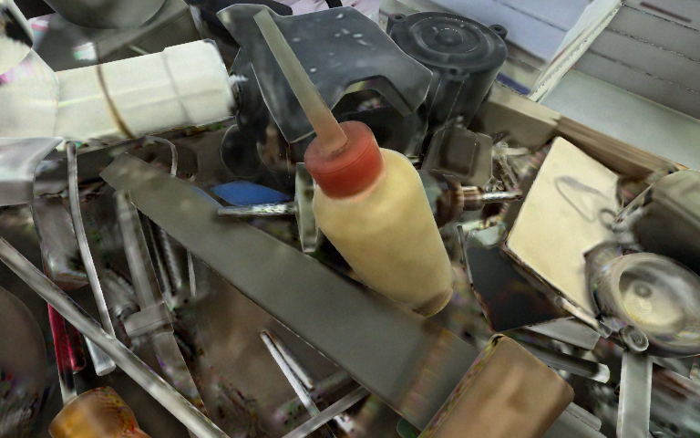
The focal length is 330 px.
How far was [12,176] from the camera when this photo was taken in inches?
5.38

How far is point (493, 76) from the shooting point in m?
0.214

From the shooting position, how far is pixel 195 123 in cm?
20.5

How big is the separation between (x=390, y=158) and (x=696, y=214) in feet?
0.542

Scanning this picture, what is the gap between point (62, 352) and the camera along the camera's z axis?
139 millimetres

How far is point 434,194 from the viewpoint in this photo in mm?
171

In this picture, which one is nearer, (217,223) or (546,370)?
(546,370)

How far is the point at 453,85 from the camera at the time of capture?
200mm

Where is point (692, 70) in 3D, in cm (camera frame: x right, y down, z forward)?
(40.6, -17.6, 38.6)

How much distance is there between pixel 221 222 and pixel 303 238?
4.4 centimetres

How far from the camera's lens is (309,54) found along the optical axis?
7.08 inches

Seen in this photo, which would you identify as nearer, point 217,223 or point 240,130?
point 217,223

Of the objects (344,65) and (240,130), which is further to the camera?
(240,130)

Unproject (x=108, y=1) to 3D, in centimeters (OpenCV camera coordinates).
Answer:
(-15.4, -13.9, 20.8)

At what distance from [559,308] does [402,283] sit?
0.299 ft

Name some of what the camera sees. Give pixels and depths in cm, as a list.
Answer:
- long flat metal strip (358, 346): 13.2 cm
- cream rectangular board (576, 203): 19.6 cm

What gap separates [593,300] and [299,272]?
0.148 metres

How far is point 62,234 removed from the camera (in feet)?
0.541
